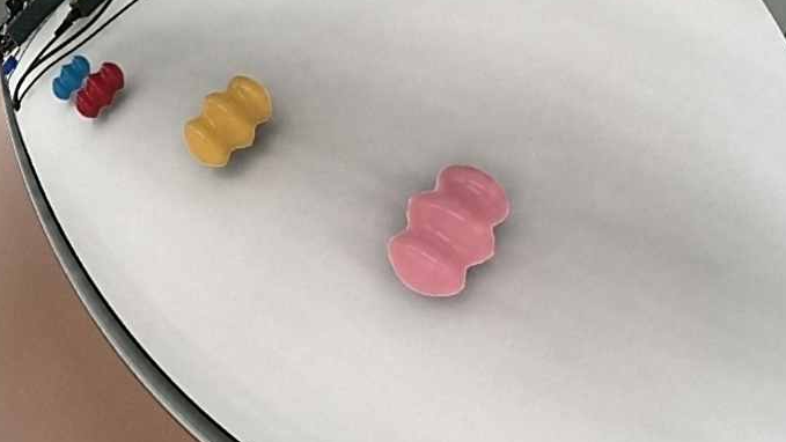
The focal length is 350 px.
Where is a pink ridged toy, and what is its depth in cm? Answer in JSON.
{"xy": [467, 201], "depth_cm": 8.6}
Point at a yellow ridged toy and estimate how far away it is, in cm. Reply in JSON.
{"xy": [223, 129], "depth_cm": 10.4}
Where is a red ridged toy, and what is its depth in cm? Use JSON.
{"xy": [104, 83], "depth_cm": 12.9}
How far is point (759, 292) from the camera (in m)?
0.095
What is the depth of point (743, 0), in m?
0.226
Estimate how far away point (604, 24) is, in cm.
16.4
